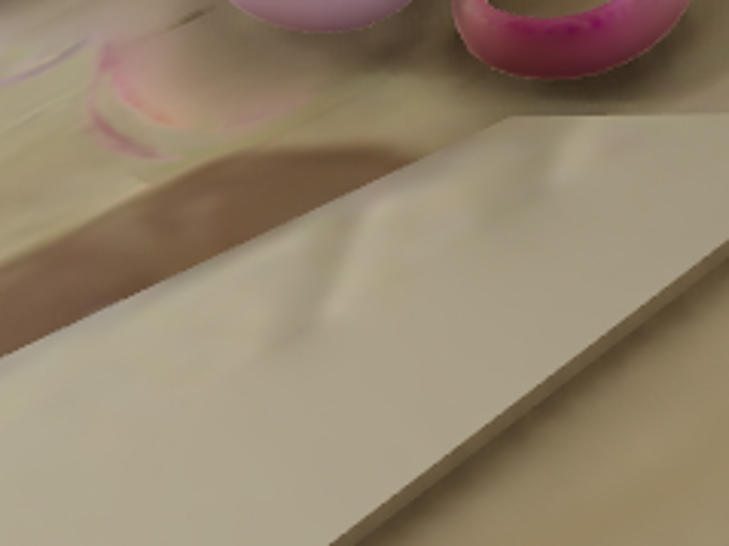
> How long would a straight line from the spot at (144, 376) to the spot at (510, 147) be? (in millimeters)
36 mm.
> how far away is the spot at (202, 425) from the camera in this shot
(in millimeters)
123 mm.
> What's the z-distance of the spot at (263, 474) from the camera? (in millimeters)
118 mm.
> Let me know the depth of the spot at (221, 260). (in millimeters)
134 mm.
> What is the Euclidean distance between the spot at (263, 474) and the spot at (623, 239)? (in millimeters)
34 mm.
